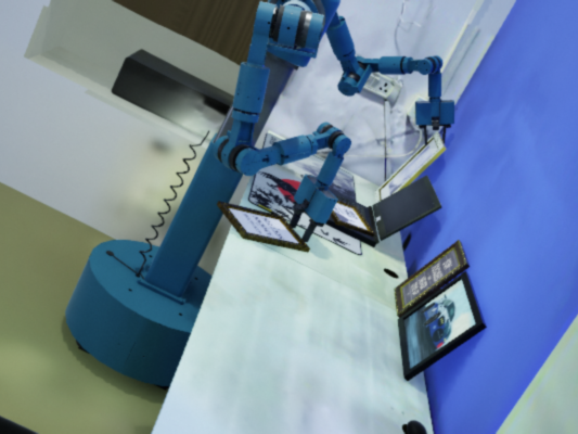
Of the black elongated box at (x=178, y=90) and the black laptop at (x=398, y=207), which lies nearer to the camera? The black laptop
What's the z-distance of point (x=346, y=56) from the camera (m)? 3.18 metres
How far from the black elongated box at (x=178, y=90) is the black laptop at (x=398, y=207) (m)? 1.19 metres
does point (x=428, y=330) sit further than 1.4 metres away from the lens Yes
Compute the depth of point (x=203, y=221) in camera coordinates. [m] 2.85 metres
